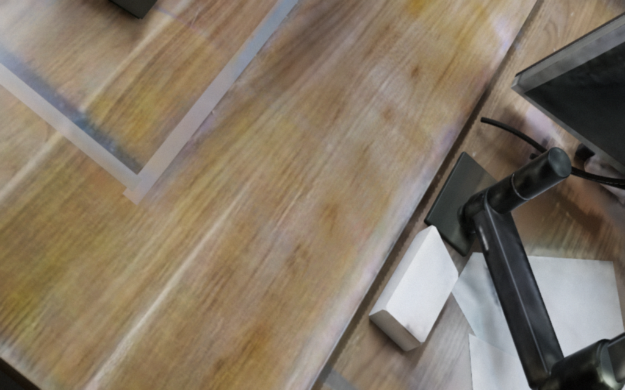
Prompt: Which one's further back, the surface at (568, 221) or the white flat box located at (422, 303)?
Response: The surface at (568, 221)

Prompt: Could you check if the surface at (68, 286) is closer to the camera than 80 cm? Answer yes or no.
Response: No

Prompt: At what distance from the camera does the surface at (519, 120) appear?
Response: 145.4 cm

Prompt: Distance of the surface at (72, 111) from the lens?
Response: 104.1 cm

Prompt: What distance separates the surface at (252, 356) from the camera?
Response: 104.5 cm

